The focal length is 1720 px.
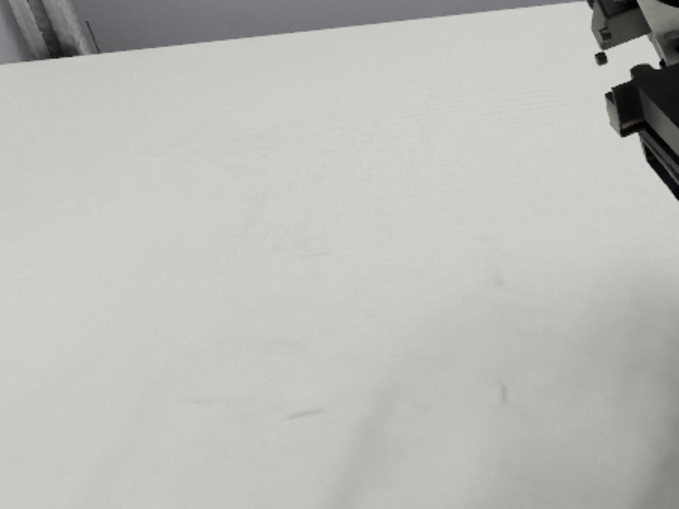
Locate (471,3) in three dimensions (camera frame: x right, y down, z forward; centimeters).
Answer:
(6.8, -12.8, 88.8)

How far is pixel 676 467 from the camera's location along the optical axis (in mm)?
499

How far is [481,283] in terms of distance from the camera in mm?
614

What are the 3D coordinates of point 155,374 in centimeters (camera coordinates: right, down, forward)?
(-6.5, 4.3, 62.7)

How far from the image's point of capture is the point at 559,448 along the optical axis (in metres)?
0.524

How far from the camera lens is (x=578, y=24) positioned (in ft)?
2.515

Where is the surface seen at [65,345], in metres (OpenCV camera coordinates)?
(-0.101, 0.034, 0.662)

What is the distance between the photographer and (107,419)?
61.1 cm

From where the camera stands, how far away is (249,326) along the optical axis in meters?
0.636

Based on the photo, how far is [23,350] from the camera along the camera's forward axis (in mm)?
668

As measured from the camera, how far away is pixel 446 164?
69.4 centimetres

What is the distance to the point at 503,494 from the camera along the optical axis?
0.513 metres
